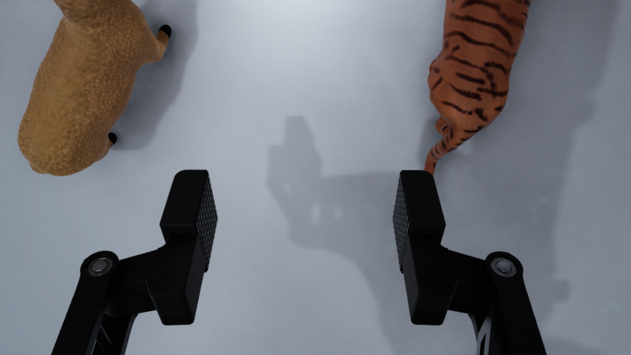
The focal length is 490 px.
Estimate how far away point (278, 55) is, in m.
0.191
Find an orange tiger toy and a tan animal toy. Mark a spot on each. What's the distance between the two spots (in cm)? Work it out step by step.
Orange tiger toy: at (460, 100), depth ≈ 14.0 cm
Tan animal toy: at (71, 92), depth ≈ 15.0 cm
Gap across the image ≈ 11.7 cm
Depth gap = 15.0 - 14.0 = 1.0 cm
Total distance = √(gap across the image² + depth gap²) = √(11.7² + 1.0²) = 11.7 cm
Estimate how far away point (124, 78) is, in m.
0.160
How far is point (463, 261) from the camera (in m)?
0.104
